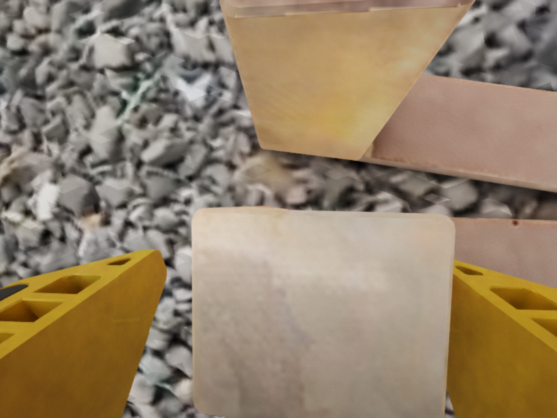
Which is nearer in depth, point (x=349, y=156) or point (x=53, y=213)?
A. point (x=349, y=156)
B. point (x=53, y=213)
A.
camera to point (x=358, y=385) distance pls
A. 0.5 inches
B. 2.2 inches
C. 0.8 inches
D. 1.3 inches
B.
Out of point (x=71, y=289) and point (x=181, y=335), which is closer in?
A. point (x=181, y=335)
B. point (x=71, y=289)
B.
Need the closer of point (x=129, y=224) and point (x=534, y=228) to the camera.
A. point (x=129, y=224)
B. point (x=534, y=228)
B.
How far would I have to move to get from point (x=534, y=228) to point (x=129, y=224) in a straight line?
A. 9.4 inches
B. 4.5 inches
A.
